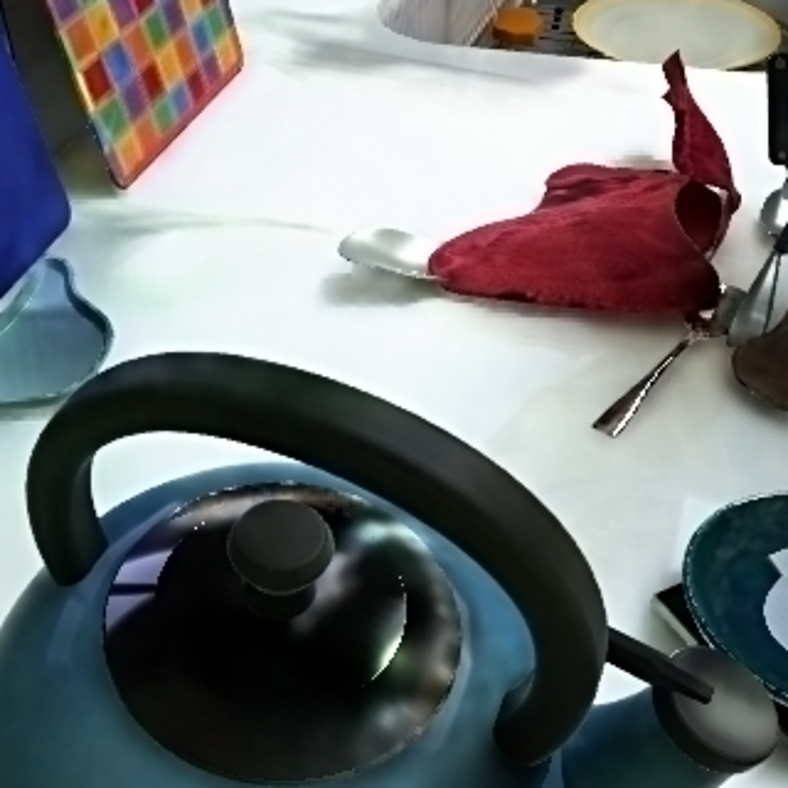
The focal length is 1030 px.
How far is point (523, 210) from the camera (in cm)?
72.4
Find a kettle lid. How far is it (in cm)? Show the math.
Position in the image: (257, 592)
Edge pixels: (100, 635), (462, 635)
Size in the image = 462 - 100 = 362 px
Actual size: about 10.0 cm
Distance from the camera = focal length * actual size / size in the image = 1030 * 10.0 / 362 = 28.5 cm
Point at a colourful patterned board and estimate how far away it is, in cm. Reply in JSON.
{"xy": [153, 8], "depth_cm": 77.5}
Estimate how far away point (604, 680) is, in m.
0.461
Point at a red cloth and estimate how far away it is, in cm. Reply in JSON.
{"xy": [663, 247], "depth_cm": 63.6}
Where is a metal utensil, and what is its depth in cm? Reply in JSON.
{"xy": [730, 306], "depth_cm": 63.3}
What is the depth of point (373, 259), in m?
0.655
